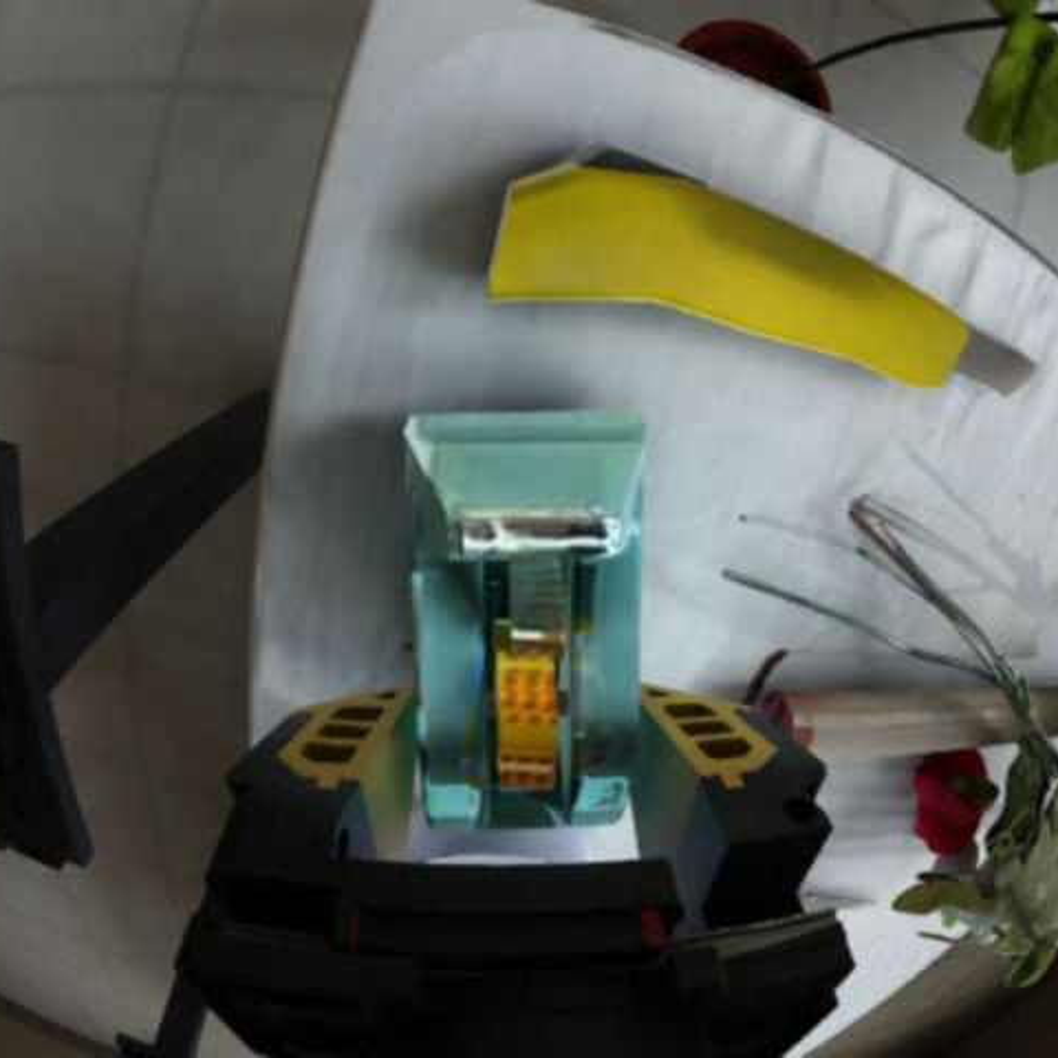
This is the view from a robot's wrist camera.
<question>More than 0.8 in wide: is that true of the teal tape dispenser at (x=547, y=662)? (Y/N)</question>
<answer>Y</answer>
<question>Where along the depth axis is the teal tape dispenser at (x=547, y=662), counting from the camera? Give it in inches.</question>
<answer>4.9 in</answer>
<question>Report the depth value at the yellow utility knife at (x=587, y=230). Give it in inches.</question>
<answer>4.4 in</answer>
